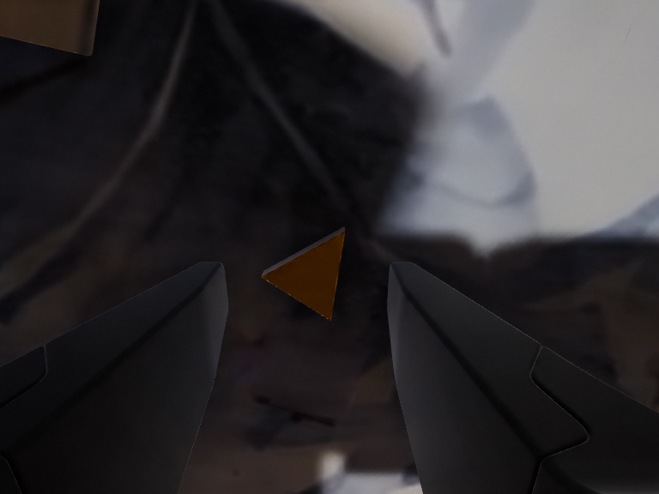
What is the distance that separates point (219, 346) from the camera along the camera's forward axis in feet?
0.26

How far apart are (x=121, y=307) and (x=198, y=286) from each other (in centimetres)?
1.2

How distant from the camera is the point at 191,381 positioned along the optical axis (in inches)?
2.65

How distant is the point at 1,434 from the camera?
0.04 m

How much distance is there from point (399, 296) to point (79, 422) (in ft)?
0.15

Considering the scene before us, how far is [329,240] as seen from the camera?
0.09 meters

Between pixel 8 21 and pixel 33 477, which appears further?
pixel 8 21

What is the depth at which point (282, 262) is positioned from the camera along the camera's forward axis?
9.5 centimetres

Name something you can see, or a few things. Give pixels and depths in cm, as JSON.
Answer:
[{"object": "triangular tile", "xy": [317, 268], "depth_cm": 9.3}]

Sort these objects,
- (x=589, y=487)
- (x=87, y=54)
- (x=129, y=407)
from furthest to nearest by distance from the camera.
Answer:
(x=87, y=54) > (x=129, y=407) > (x=589, y=487)

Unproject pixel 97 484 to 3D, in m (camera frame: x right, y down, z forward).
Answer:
(-0.023, 0.024, 0.046)

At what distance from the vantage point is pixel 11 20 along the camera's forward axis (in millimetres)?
64

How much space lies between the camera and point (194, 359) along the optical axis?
0.07 metres

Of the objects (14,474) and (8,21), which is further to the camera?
(8,21)

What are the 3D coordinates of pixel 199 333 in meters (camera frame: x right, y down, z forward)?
(-0.020, 0.013, 0.069)

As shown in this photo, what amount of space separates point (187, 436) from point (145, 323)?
0.069 feet

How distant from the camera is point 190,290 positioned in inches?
2.68
